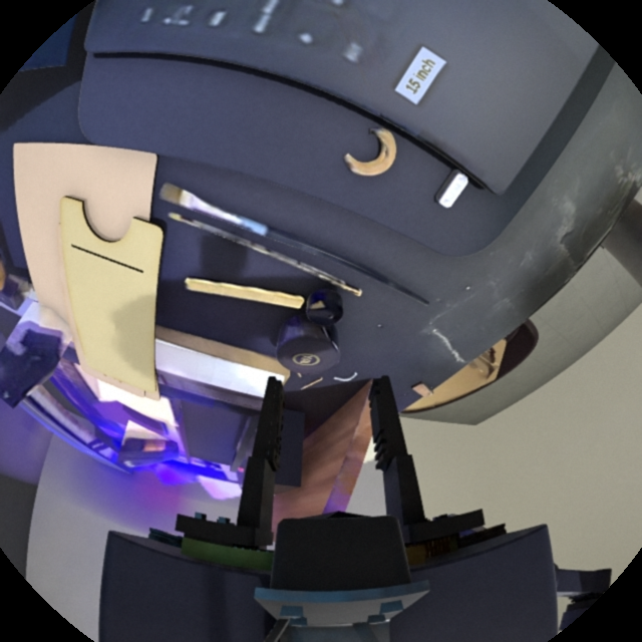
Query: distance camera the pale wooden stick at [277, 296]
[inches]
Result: 7.8 inches
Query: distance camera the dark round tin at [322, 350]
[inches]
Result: 8.3 inches
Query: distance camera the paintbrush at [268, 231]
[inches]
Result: 6.2 inches
